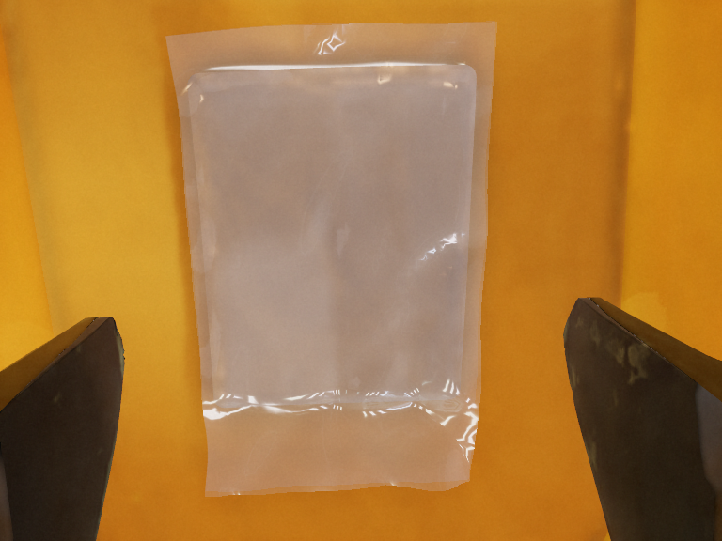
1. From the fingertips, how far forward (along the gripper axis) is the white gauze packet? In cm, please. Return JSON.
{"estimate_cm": 4.8}
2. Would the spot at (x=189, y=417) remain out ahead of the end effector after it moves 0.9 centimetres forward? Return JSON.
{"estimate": true}
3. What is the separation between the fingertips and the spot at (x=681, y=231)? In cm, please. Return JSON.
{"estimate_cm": 7.8}
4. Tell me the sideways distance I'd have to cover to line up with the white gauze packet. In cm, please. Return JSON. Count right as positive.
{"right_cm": -0.7}
